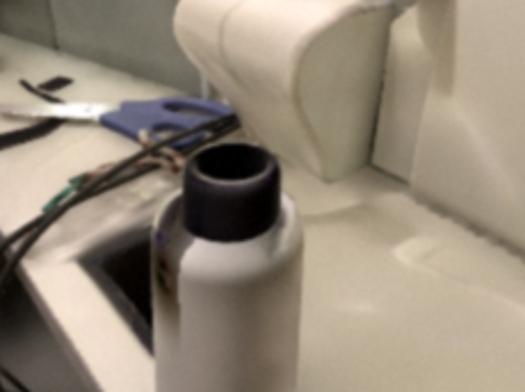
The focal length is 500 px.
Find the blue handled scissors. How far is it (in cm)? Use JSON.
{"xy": [119, 112], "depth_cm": 41.2}
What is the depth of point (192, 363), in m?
0.139
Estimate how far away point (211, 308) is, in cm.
12.6
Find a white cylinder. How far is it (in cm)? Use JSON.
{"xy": [199, 240], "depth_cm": 12.6}
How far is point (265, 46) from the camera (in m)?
0.276
